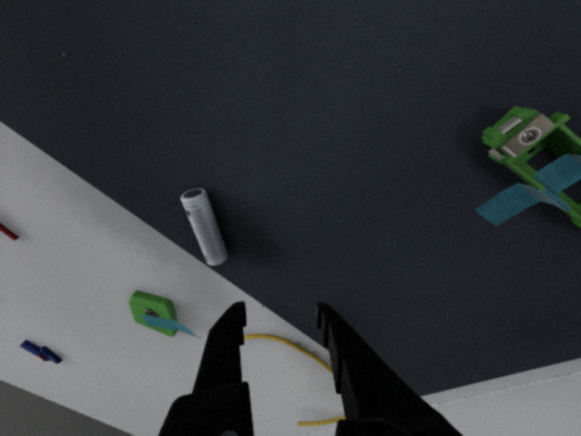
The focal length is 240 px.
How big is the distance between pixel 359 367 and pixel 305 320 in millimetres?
121

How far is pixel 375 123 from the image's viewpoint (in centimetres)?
10.9

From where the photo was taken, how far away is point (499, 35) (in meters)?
0.087

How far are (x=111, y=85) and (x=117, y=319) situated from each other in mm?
232

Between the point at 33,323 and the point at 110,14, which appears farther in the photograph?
the point at 33,323

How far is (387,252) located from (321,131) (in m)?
0.082

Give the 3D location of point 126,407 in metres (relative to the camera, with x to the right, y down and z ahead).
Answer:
(-0.275, 0.317, 0.404)

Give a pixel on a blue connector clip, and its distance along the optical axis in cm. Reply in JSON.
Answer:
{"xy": [27, 344], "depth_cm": 31.5}

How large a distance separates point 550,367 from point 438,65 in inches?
9.15

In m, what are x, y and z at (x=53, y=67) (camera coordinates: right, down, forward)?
(-0.117, -0.074, 0.119)

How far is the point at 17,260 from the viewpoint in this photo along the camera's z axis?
220mm

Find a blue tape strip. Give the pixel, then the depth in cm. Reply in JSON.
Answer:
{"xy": [563, 176], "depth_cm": 10.5}

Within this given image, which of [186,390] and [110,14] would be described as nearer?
[110,14]

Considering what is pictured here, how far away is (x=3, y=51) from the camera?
0.391 ft

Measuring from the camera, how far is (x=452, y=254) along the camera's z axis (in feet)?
0.455

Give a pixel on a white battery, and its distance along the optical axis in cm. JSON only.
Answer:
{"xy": [217, 256], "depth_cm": 15.2}

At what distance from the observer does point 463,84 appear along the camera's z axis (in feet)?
0.315

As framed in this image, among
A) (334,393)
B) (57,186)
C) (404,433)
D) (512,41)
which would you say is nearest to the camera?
(404,433)

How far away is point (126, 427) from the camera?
47.6 cm

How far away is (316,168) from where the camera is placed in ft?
0.409

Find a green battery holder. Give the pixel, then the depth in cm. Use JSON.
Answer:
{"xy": [515, 128], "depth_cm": 9.1}

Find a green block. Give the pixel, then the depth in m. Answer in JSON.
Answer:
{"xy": [161, 318], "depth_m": 0.216}
